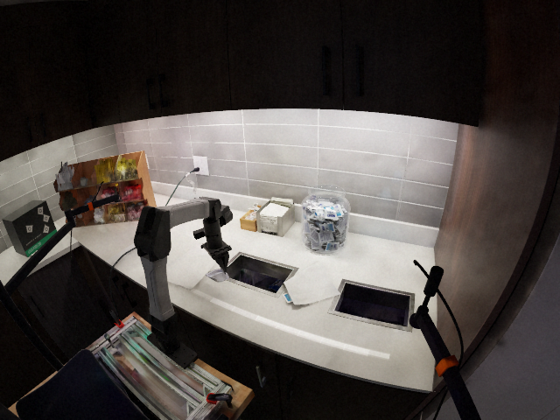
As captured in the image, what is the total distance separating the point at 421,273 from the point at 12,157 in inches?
99.41

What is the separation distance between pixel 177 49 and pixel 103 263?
1120mm

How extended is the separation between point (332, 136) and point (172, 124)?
3.399ft

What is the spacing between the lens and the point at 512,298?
0.324 meters

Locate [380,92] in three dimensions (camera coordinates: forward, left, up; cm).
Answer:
(65.2, -29.0, 34.0)

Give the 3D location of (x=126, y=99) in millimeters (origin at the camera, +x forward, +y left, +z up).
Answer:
(1143, 840, 606)

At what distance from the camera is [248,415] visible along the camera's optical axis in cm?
111.5

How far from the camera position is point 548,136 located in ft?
0.709

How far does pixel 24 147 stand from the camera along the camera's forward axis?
0.962 metres

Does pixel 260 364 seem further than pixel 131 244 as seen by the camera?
No

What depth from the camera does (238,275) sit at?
123.2 cm

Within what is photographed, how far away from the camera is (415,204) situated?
1046mm

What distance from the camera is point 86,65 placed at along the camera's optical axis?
3.935ft

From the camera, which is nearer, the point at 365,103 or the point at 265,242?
the point at 365,103

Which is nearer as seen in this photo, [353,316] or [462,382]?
[462,382]

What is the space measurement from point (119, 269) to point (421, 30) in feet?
4.774

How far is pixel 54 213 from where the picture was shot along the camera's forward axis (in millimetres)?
1462
